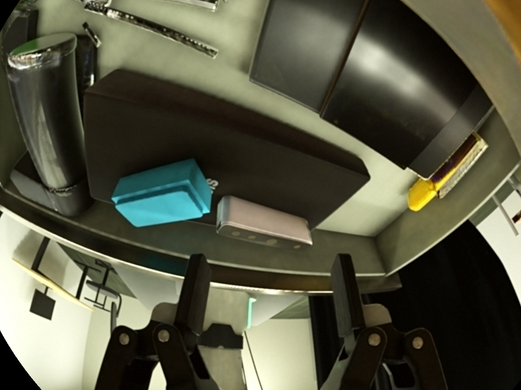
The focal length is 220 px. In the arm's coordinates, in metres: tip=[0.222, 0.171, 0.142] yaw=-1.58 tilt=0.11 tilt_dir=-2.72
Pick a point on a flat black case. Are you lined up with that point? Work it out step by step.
Flat black case: pixel (204, 103)
Going straight down, the gripper lands at: (268, 179)
Error right in the picture ≈ -0.037 m
Error up in the picture ≈ 0.052 m
Picture right, in the arm's axes = (cos(yaw), sin(yaw)) = (cos(-1.58), sin(-1.58)) = (-0.009, -1.000)
Picture up, in the arm's axes = (-sin(yaw), cos(yaw)) = (1.000, -0.009)
Move = error right * picture right + error up * picture up = -0.037 * (-0.009, -1.000) + 0.052 * (1.000, -0.009) = (0.052, 0.037) m
Goal = tip + move = (0.222, 0.171) + (0.052, 0.037) = (0.274, 0.208) m
Length of the move = sqrt(0.052^2 + 0.037^2) = 0.064 m
Lined up (within 0.02 m)? 0.064 >= 0.02, so no
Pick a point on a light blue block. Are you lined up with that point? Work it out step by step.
Light blue block: pixel (159, 189)
Going straight down, the gripper lands at: (268, 179)
Error right in the picture ≈ -0.064 m
Error up in the picture ≈ 0.018 m, after correcting for the viewing angle (in raw pixels, the point is below the landing spot)
Picture right, in the arm's axes = (cos(yaw), sin(yaw)) = (cos(-1.58), sin(-1.58)) = (-0.009, -1.000)
Picture up, in the arm's axes = (-sin(yaw), cos(yaw)) = (1.000, -0.009)
Move = error right * picture right + error up * picture up = -0.064 * (-0.009, -1.000) + 0.018 * (1.000, -0.009) = (0.019, 0.064) m
Goal = tip + move = (0.222, 0.171) + (0.019, 0.064) = (0.241, 0.235) m
Length of the move = sqrt(0.019^2 + 0.064^2) = 0.067 m
Lined up (within 0.02 m)? 0.067 >= 0.02, so no
